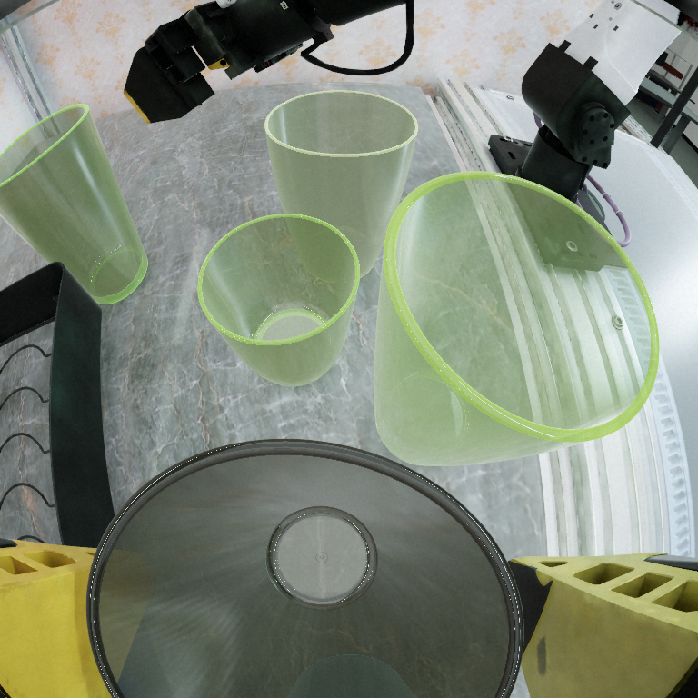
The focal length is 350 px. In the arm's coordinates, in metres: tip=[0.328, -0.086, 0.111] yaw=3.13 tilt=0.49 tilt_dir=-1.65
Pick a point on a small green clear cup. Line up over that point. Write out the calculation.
Small green clear cup: pixel (302, 287)
Going straight down, the gripper lands at: (330, 545)
Offset right in the image ≈ -0.020 m
Offset up in the image ≈ 0.149 m
Image right, in the arm's axes = (cos(yaw), sin(yaw)) = (cos(3.13), sin(3.13)) = (-1.000, 0.012)
Image up, in the arm's axes = (-sin(yaw), cos(yaw)) = (-0.012, -1.000)
Move = offset right × image right + offset up × image up = -0.020 × (-1.000, 0.012) + 0.149 × (-0.012, -1.000) = (0.018, -0.149) m
Target = tip + move = (0.328, -0.086) + (0.018, -0.149) = (0.346, -0.235) m
Length of the move = √(0.018² + (-0.149)²) = 0.150 m
Lined up already (within 0.02 m)? 0.150 ≥ 0.02, so no
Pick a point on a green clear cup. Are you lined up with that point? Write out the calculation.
Green clear cup: pixel (459, 335)
Going straight down, the gripper lands at: (330, 545)
Offset right in the image ≈ 0.066 m
Offset up in the image ≈ 0.104 m
Image right, in the arm's axes = (cos(yaw), sin(yaw)) = (cos(3.13), sin(3.13)) = (-1.000, 0.012)
Image up, in the arm's axes = (-sin(yaw), cos(yaw)) = (-0.012, -1.000)
Move = offset right × image right + offset up × image up = 0.066 × (-1.000, 0.012) + 0.104 × (-0.012, -1.000) = (-0.067, -0.103) m
Target = tip + move = (0.328, -0.086) + (-0.067, -0.103) = (0.261, -0.189) m
Length of the move = √((-0.067)² + (-0.103)²) = 0.123 m
Lined up (within 0.02 m)? 0.123 ≥ 0.02, so no
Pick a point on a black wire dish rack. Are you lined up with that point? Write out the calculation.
Black wire dish rack: pixel (74, 520)
Going straight down, the gripper lands at: (330, 545)
Offset right in the image ≈ -0.117 m
Offset up in the image ≈ 0.000 m
Image right, in the arm's axes = (cos(yaw), sin(yaw)) = (cos(3.13), sin(3.13)) = (-1.000, 0.012)
Image up, in the arm's axes = (-sin(yaw), cos(yaw)) = (-0.012, -1.000)
Move = offset right × image right + offset up × image up = -0.117 × (-1.000, 0.012) + 0.000 × (-0.012, -1.000) = (0.117, -0.001) m
Target = tip + move = (0.328, -0.086) + (0.117, -0.001) = (0.445, -0.087) m
Length of the move = √(0.117² + (-0.001)²) = 0.117 m
Lined up (within 0.02 m)? 0.117 ≥ 0.02, so no
